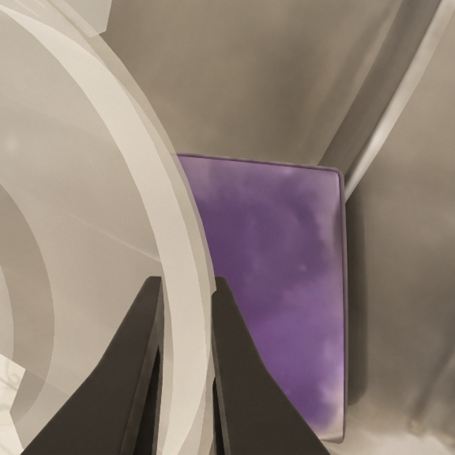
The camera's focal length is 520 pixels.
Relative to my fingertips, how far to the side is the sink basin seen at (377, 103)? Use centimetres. 9 centimeters right.
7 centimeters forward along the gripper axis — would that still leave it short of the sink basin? Yep.
